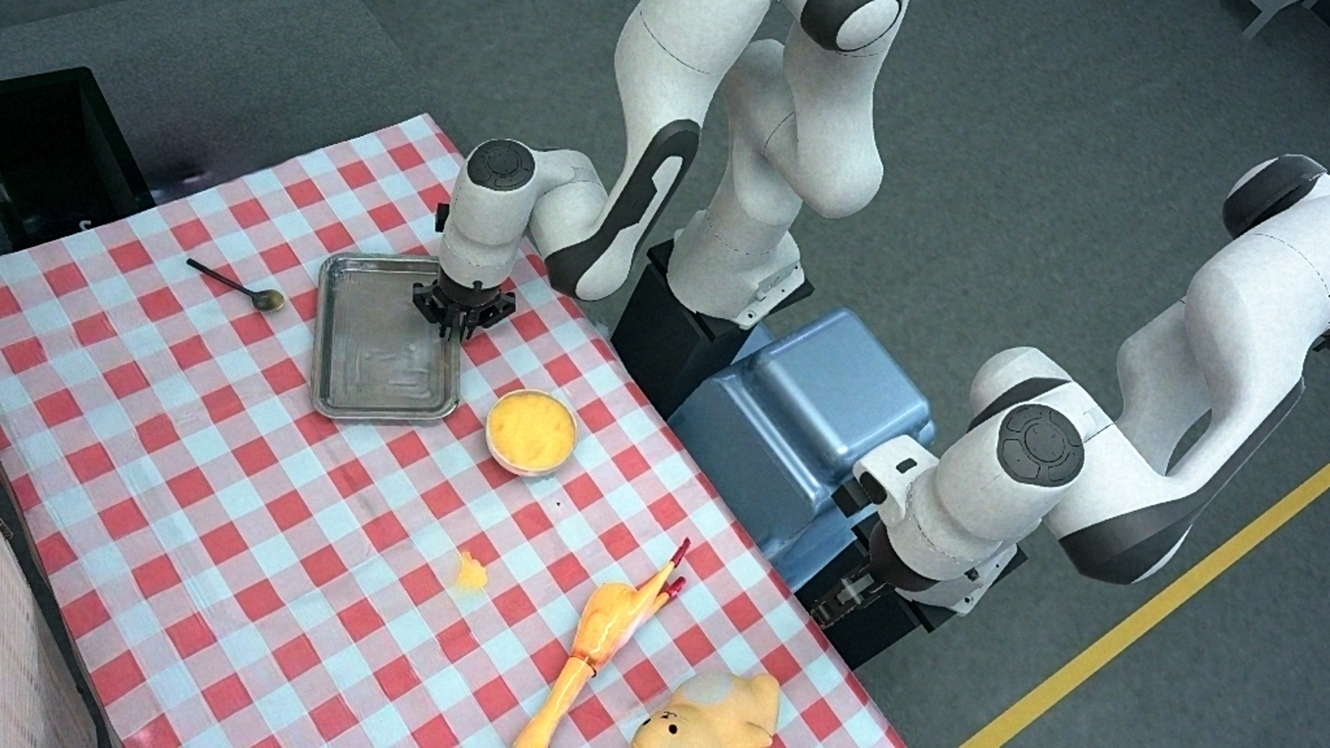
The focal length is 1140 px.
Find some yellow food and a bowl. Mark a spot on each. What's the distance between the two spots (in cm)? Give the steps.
Yellow food: pixel (524, 443), depth ≈ 141.9 cm
Bowl: pixel (518, 469), depth ≈ 139.2 cm
Gap across the image ≈ 3.0 cm
Depth gap = 141.9 - 139.2 = 2.7 cm
Straight-line distance = √(gap across the image² + depth gap²) = √(3.0² + 2.7²) = 4.0 cm
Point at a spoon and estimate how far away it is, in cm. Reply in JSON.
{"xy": [269, 299], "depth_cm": 146.2}
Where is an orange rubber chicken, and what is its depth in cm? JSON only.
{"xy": [602, 631], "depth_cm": 130.9}
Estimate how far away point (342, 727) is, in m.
1.227
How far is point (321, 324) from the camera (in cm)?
145.3
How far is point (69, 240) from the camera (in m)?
1.422
